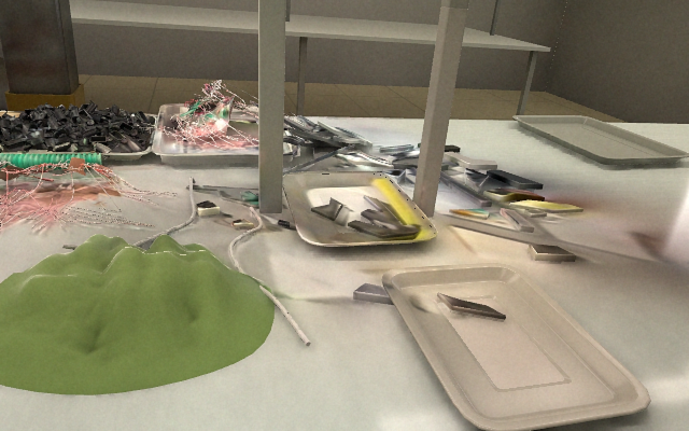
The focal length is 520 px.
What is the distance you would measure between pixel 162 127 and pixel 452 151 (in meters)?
0.598

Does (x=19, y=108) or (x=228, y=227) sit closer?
(x=228, y=227)

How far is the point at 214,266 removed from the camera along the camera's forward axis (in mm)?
553

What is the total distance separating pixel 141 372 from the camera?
44.6 centimetres

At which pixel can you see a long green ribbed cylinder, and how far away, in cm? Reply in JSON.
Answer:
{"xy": [8, 171], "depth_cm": 75.0}

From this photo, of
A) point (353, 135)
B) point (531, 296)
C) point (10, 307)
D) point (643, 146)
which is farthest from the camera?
point (643, 146)

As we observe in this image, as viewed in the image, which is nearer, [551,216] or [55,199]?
[55,199]

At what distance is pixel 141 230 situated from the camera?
690 mm

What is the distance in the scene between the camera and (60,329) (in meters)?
0.471

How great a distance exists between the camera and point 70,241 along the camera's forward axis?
2.120 ft

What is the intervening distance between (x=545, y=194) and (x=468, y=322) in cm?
47.3

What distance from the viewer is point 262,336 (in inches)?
20.07

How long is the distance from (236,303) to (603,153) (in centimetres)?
101.2

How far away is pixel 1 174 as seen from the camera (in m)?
0.763

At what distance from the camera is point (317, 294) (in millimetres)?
587

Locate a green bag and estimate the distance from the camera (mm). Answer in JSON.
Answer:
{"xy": [154, 320], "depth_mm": 478}

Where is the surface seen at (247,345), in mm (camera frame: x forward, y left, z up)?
(494, 92, -122)

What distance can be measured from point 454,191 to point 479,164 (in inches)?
5.79

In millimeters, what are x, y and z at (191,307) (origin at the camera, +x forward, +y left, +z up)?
(516, 151, -90)
